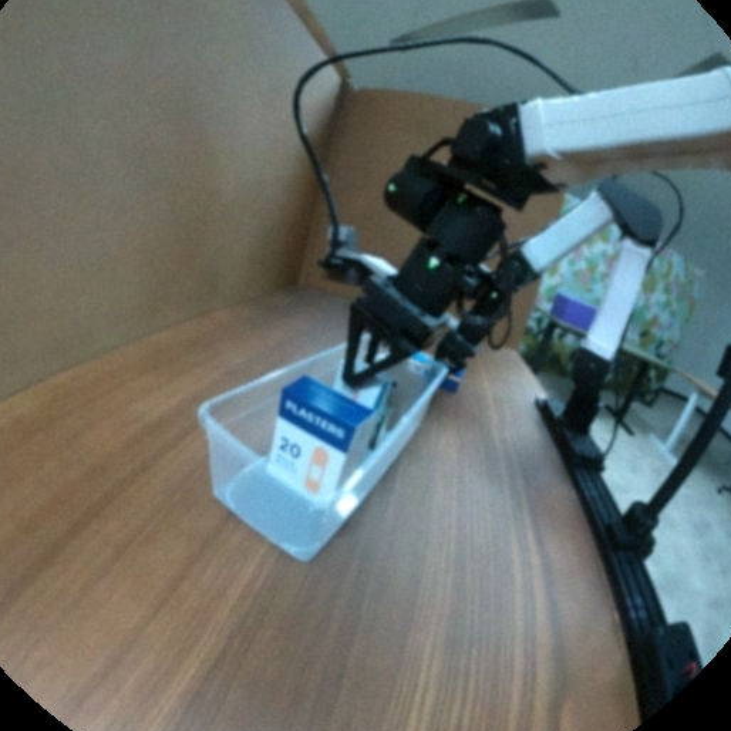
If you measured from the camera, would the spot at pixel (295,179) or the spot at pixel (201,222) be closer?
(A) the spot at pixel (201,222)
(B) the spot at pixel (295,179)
A

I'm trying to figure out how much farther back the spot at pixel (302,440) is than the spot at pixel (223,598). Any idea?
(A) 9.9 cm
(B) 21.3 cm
A

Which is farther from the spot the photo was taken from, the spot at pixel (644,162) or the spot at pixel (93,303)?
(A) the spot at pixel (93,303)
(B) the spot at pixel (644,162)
A

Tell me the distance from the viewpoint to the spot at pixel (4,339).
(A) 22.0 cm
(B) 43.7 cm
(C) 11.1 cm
A

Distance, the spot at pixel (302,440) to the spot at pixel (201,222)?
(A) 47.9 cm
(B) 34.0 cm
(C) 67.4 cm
A

